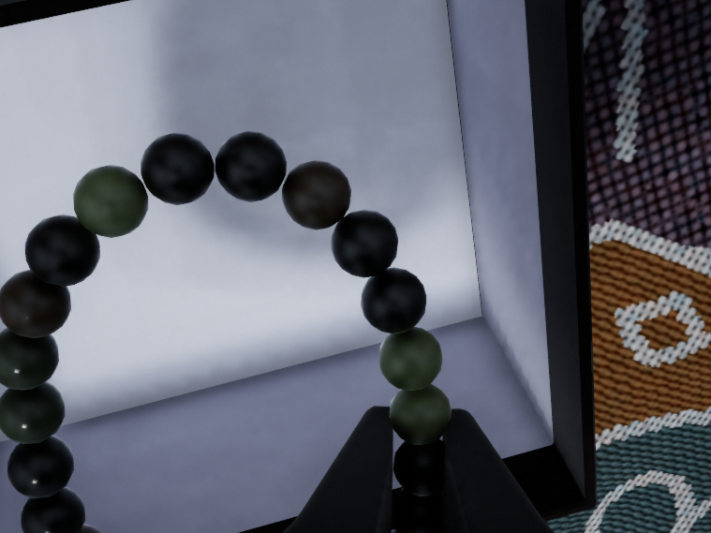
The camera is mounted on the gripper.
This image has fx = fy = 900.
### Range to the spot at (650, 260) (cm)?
20.8 centimeters

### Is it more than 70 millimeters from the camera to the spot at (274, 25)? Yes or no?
yes

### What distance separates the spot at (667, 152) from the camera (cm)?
19.4 centimeters

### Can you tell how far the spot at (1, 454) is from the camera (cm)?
19.1 centimeters

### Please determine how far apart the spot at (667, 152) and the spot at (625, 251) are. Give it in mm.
25 millimeters

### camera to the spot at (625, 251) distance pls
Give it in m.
0.205 meters

